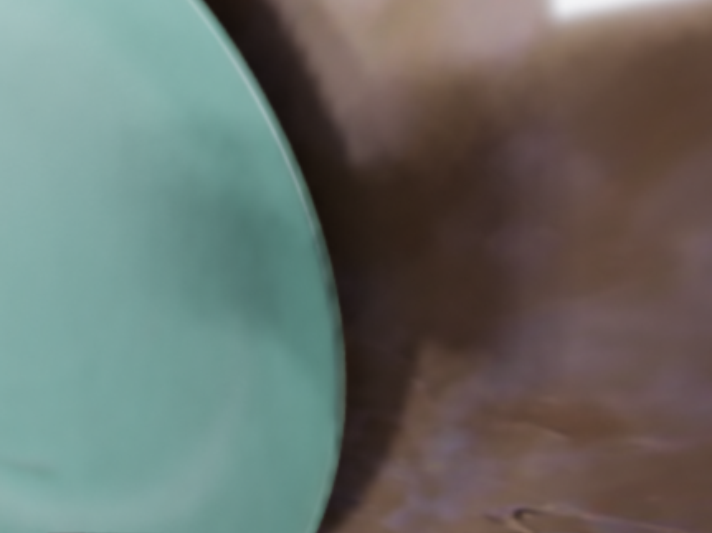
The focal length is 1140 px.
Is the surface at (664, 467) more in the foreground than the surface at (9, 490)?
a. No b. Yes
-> b
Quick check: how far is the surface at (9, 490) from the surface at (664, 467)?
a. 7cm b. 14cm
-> b
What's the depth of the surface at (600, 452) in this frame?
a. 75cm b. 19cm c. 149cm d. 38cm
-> b
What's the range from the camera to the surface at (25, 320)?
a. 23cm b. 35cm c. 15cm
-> a
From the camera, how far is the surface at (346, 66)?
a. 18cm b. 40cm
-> a
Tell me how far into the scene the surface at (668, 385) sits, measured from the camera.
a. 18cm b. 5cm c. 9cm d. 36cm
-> a
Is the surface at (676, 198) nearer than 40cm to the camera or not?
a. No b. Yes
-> b
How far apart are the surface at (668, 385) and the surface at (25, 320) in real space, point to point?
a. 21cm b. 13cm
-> b
